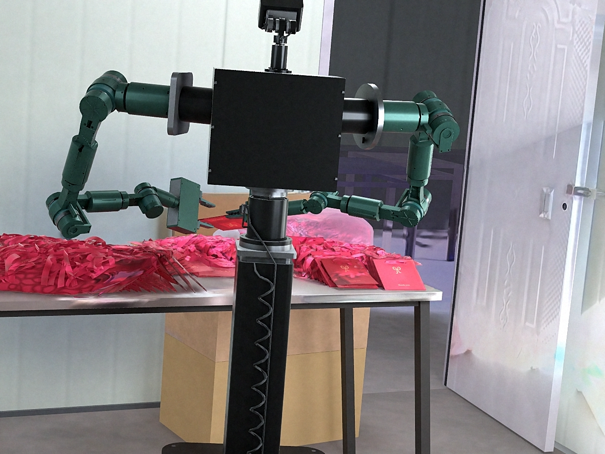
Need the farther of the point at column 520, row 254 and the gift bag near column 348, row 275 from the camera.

The point at column 520, row 254.

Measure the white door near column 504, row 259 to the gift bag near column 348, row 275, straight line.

1.43 m.

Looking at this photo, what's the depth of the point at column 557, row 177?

4.30 m.

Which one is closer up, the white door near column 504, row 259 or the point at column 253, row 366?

The point at column 253, row 366.

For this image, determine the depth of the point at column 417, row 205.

3.09 m.

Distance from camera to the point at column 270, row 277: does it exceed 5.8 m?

No.

